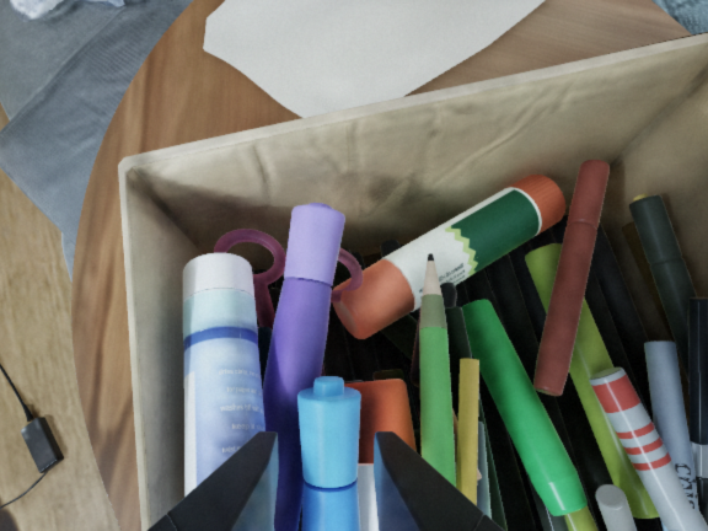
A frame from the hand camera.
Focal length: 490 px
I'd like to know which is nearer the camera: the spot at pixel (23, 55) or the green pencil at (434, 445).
Of the spot at pixel (23, 55) and the green pencil at (434, 445), the lower depth value goes to the green pencil at (434, 445).

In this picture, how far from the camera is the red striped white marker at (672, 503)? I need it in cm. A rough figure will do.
The distance from the camera to the red striped white marker at (672, 503) is 16 centimetres.

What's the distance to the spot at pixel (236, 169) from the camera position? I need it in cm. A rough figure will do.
The depth of the spot at pixel (236, 169) is 16 centimetres.

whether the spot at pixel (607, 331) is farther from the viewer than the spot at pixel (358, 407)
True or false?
True.

